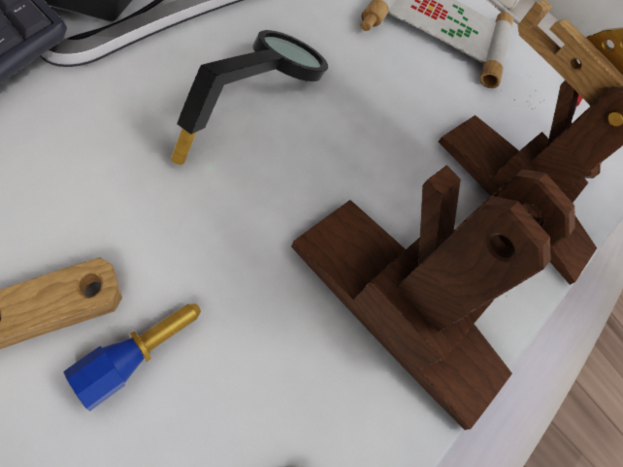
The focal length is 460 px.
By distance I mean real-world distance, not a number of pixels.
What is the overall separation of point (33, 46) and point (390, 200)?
0.23 meters

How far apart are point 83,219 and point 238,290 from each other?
8.6cm

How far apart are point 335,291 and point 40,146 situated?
179mm

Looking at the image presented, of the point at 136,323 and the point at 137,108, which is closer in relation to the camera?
the point at 136,323

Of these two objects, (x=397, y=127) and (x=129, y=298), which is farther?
(x=397, y=127)

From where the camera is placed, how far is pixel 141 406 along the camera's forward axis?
0.585 ft

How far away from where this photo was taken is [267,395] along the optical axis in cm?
19.1

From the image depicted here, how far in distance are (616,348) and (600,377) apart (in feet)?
0.47

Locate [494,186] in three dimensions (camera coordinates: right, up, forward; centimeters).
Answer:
(10.9, 3.0, 26.1)

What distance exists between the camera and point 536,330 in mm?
235

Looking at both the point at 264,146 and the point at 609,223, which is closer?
the point at 264,146

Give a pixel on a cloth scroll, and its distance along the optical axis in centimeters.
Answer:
(435,20), 33.0 centimeters

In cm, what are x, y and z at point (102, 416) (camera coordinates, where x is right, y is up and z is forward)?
(-9.3, -7.4, 17.3)

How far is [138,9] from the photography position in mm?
281

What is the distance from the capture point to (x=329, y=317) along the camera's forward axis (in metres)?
0.21

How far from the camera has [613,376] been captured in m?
1.16

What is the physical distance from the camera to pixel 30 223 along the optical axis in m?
0.20

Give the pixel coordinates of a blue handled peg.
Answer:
[108,369]

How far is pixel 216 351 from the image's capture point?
0.20 meters

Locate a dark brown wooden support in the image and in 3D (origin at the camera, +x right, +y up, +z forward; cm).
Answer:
(438, 295), at (4.7, -2.3, 16.5)
